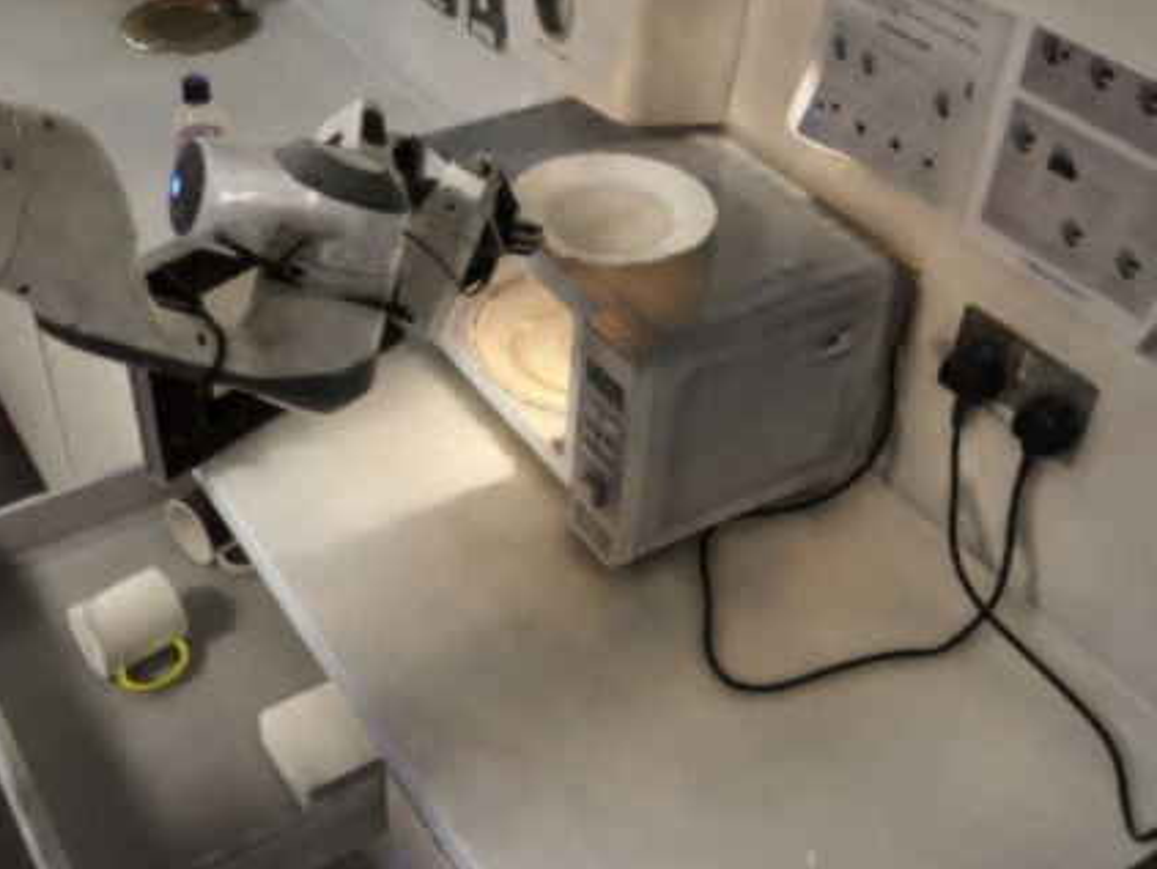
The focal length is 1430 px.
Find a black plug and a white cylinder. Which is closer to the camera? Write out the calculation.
Black plug: at (982, 387), depth ≈ 123.0 cm
White cylinder: at (124, 612), depth ≈ 145.8 cm
Compare the depths: 123.0 < 145.8
Closer to the camera: black plug
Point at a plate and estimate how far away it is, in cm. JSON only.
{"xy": [601, 187], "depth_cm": 133.0}
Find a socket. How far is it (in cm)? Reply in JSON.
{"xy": [1059, 379], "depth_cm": 117.9}
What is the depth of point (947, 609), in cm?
130.1
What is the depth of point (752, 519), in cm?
139.0
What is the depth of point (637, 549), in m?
1.31
